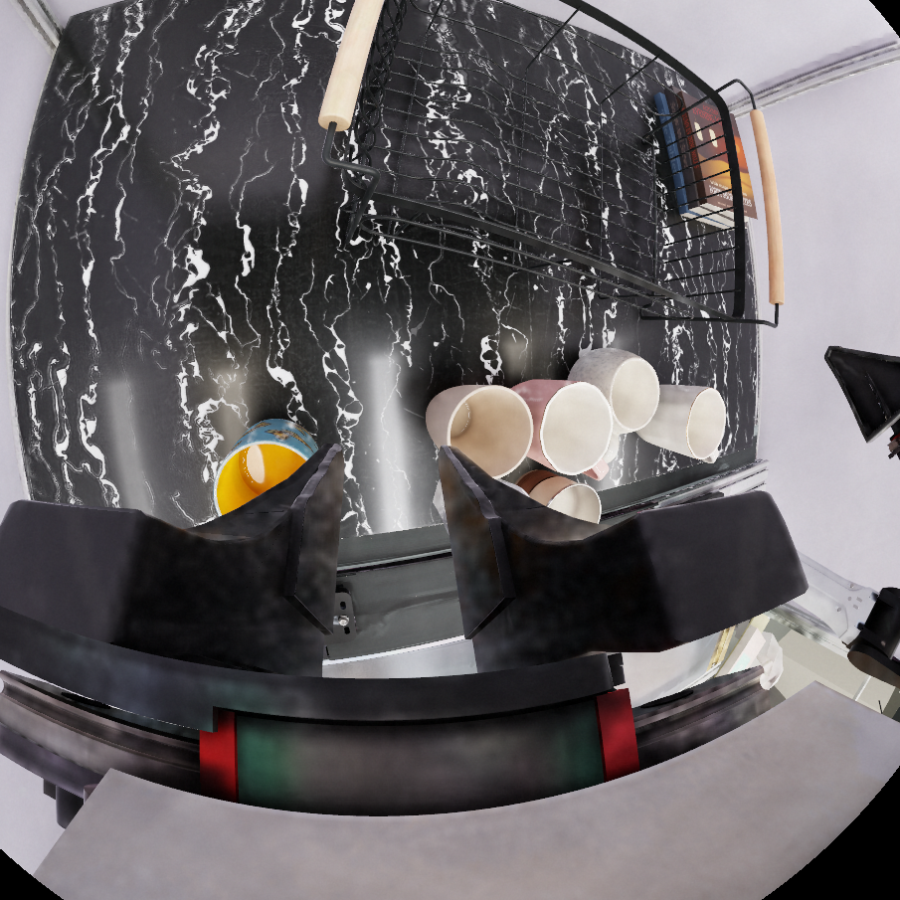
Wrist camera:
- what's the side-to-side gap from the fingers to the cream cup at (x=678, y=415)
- right 31.3 cm
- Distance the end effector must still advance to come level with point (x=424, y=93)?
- 44.1 cm
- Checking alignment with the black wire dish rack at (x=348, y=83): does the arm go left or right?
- left
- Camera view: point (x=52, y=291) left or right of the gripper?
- left
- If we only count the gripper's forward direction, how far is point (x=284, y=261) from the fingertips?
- 27.5 cm
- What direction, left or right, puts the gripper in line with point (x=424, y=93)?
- right
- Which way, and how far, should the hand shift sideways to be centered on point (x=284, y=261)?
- left 10.4 cm
